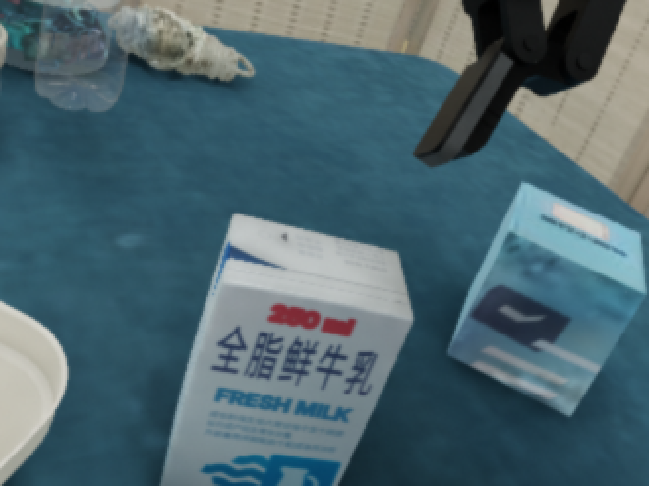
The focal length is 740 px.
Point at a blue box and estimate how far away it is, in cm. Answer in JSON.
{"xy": [551, 256], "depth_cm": 36.1}
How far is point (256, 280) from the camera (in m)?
0.230
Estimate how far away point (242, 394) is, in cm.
24.8
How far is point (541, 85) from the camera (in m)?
0.240
